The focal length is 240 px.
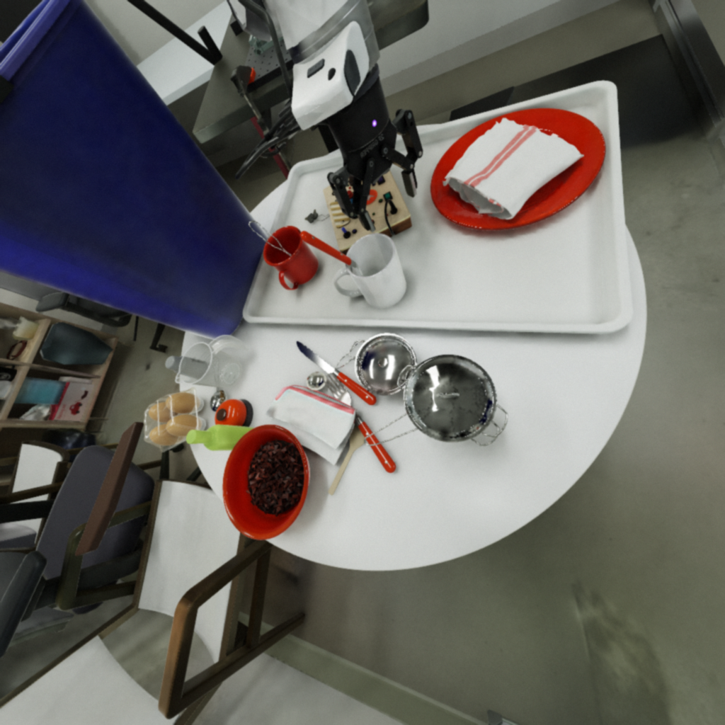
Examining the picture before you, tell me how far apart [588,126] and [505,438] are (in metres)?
0.511

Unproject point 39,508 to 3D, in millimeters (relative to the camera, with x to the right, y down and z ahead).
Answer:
(-1385, 627, 1029)

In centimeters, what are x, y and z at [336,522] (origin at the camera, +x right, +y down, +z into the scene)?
(-4.0, 24.7, 37.1)

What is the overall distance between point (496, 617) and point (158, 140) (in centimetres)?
148.3

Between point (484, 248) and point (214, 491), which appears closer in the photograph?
point (484, 248)

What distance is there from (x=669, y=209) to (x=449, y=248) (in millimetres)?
1284

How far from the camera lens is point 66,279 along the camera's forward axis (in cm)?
32.4

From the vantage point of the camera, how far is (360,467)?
382 mm

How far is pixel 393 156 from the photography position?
1.119 ft

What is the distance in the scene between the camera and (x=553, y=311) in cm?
34.6

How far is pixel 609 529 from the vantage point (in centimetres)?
78.0

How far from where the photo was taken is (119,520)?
806 mm

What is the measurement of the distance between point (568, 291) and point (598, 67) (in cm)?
196.2

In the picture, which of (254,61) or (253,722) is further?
(253,722)

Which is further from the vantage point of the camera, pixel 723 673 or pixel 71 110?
pixel 723 673

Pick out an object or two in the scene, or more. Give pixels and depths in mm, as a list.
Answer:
- folded towel (303, 412): 409 mm
- clear measuring jug (199, 359): 500 mm
- white mug (374, 291): 390 mm
- chair (183, 559): 846 mm
- white tea towel (509, 166): 380 mm
- red bowl (270, 485): 391 mm

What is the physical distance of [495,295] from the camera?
0.380 metres

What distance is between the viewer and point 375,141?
323 millimetres
